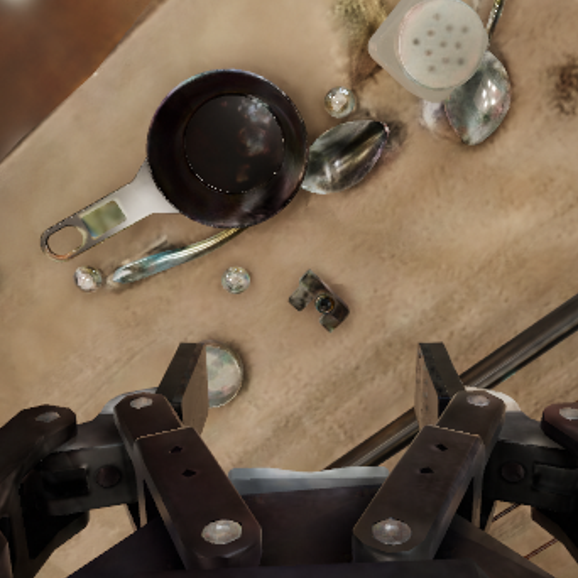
I'd like the distance from the camera to the spot at pixel 141,76. Give it in millimeters.
Somewhere near 446 millimetres.
Find the distance between the spot at pixel 174,399 and the dark measuring scoop seen at 249,137. Give it in millimeters.
302 millimetres or so.
What's the distance to the dark measuring scoop seen at 249,137 from the camera position (millimeters)?
The depth is 448 millimetres.
Depth of the spot at pixel 149,291 from the viewer (millimeters)?
486 millimetres.
Let me know whether the spot at pixel 528,53 is farther from the camera than 300 millimetres.
Yes
Compute the norm of the vector from the spot at pixel 362,404 to the spot at pixel 528,53. Give it in millimeters.
Somewhere around 248 millimetres.
I want the depth gap: how far behind the spot at pixel 174,399 is the spot at pixel 399,239 (millimeters)?
300 millimetres behind.
200 millimetres: is the spot at pixel 362,404 farther than that from the camera?
Yes
